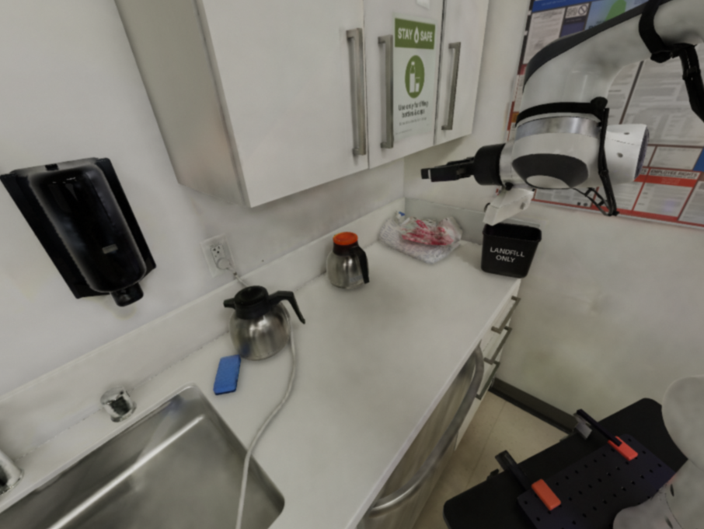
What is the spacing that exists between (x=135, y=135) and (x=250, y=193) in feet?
1.124

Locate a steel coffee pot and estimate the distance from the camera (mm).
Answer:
(249, 338), 797 mm

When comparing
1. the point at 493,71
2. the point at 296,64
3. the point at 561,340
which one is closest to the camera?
the point at 296,64

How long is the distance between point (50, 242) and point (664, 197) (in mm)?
1587

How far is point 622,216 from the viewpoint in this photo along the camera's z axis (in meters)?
0.982

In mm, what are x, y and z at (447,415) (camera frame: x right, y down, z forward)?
(295, 461, 929)

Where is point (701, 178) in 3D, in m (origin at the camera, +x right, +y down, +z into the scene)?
(0.991, -0.246, 0.832)

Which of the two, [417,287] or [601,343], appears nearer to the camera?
[417,287]

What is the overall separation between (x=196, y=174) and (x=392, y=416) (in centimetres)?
68.5

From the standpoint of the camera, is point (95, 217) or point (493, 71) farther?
point (493, 71)

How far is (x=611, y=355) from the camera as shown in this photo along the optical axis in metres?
1.194

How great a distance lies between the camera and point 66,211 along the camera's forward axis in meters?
0.505

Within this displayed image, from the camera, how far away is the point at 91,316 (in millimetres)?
682

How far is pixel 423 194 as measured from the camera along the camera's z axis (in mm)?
1437

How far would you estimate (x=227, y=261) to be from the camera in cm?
87.0

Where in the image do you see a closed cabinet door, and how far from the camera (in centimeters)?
(300,99), 54.2 centimeters

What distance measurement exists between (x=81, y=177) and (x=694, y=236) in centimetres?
155.4

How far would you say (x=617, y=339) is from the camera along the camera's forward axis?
1.155 meters

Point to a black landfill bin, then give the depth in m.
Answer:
(510,257), 1.070 m

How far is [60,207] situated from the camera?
50.0 cm
